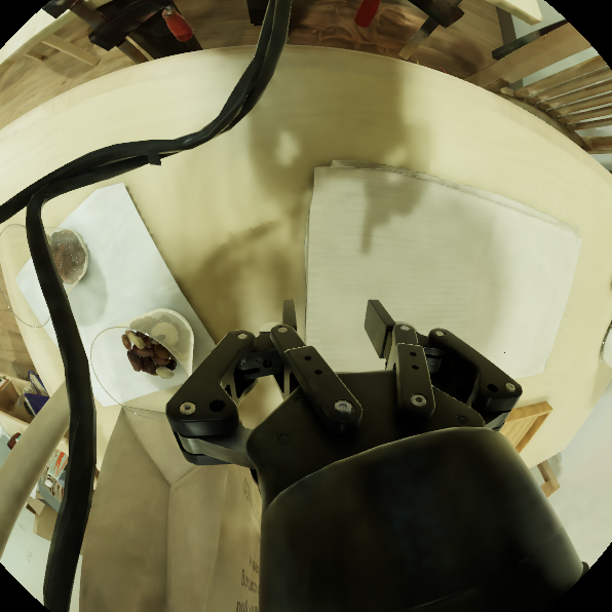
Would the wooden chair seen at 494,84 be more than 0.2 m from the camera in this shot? yes
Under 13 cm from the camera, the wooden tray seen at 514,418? no
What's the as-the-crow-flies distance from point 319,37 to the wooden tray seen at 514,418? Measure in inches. approx. 48.8 in
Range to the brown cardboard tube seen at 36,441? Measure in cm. approx. 15.7 cm
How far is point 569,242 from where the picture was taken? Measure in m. approx. 0.218 m
